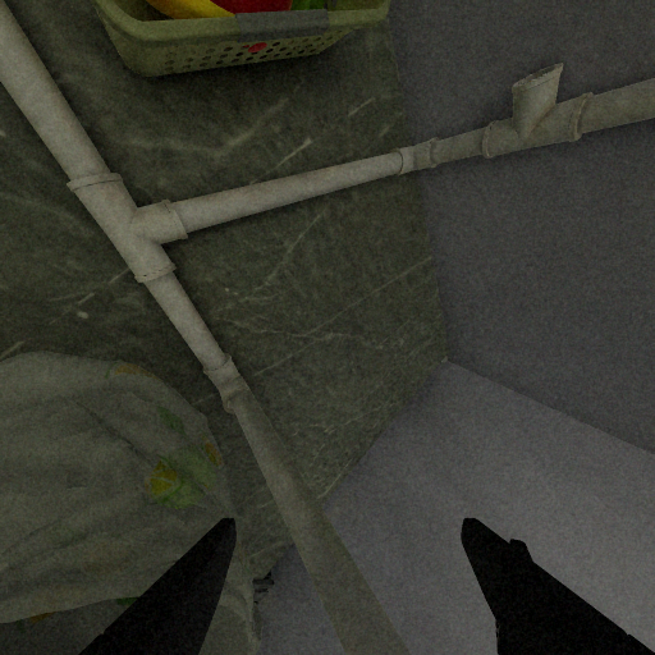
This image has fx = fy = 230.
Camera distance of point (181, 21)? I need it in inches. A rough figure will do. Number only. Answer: 5
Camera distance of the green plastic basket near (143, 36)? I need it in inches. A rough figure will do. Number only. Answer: 5
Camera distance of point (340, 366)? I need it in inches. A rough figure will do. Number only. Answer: 17
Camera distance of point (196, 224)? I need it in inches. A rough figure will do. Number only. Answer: 8
